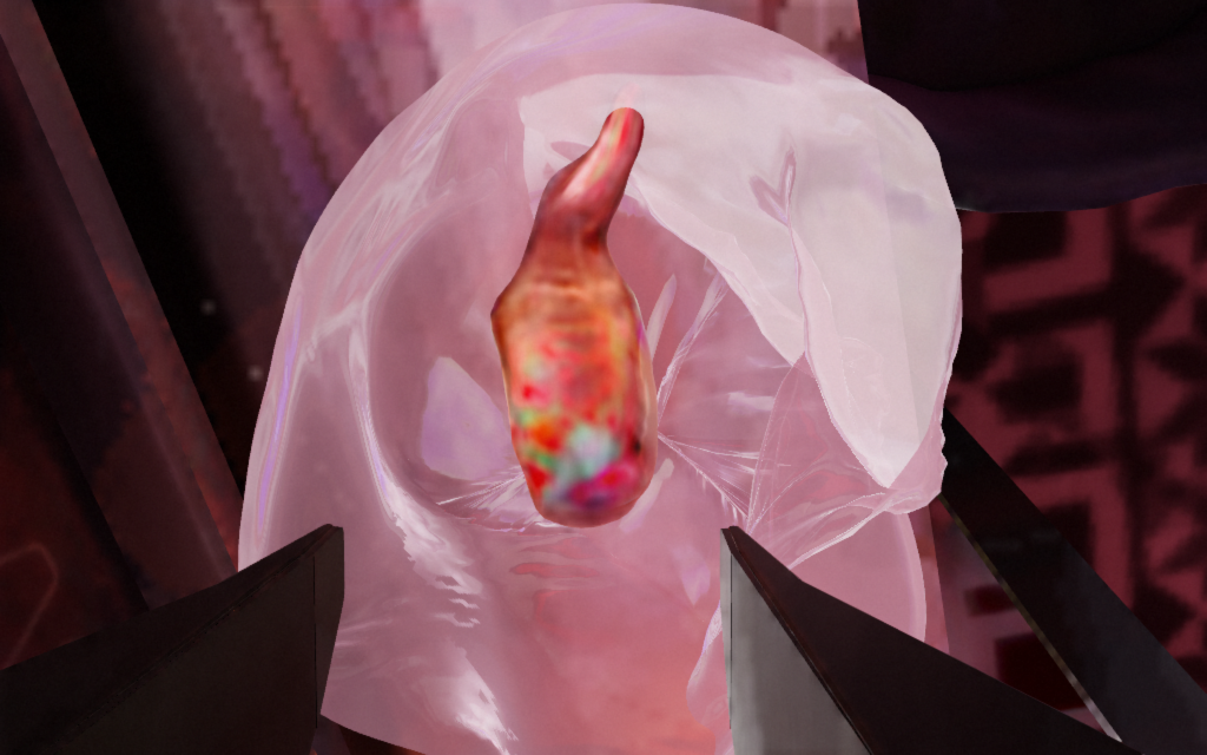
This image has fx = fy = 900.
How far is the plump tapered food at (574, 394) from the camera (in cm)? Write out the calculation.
Actual size ≈ 12.1 cm
Opposite edges: (564, 166), (581, 528)
Apparent size = √((581 − 564)² + (528 − 166)²) = 362 px
Distance from the camera = focal length × actual size ÷ apparent size = 900 × 12.1 ÷ 362 = 30.1 cm
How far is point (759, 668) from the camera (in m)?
0.106
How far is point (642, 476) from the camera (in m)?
0.301
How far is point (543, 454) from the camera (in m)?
0.291
